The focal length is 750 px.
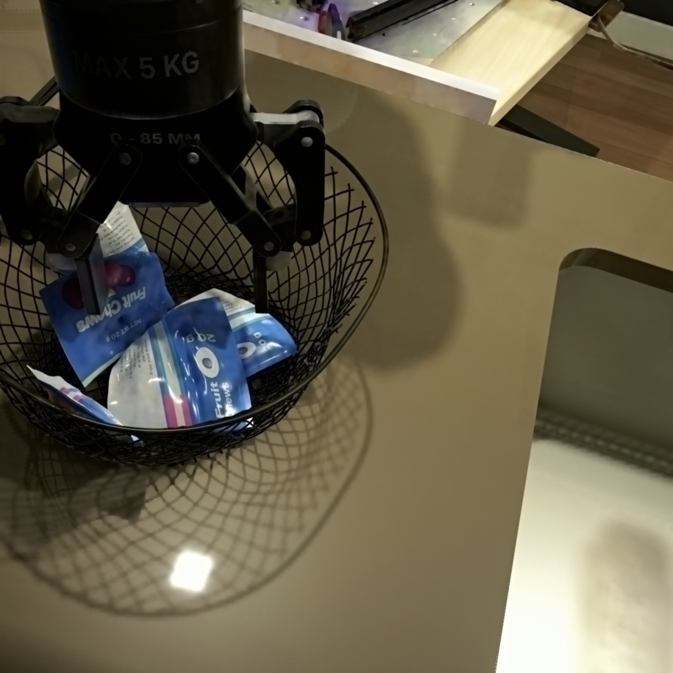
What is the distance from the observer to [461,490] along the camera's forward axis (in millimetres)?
401

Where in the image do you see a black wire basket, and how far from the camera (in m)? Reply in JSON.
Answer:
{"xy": [44, 404], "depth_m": 0.273}

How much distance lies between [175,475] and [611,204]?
371 millimetres

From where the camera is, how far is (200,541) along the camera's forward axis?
36.6cm

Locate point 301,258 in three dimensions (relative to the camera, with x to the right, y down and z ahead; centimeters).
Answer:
(-2.3, -5.0, 47.9)

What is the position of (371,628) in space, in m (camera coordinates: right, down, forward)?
(0.016, 0.137, 0.354)

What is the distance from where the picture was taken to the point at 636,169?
2.045m

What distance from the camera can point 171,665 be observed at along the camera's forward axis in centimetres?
33.2

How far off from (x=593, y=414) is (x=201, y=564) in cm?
43.6

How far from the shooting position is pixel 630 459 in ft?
2.259

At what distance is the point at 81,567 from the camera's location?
13.80 inches

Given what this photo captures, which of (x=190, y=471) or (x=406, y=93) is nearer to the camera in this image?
(x=190, y=471)

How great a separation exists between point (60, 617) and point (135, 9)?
0.256 meters

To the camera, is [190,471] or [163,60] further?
[190,471]

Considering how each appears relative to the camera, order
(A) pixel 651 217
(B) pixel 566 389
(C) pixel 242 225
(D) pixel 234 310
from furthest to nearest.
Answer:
(B) pixel 566 389 > (A) pixel 651 217 > (D) pixel 234 310 > (C) pixel 242 225

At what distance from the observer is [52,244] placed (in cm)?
34.8

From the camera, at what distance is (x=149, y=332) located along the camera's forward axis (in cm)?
40.8

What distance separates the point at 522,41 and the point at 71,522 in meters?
0.730
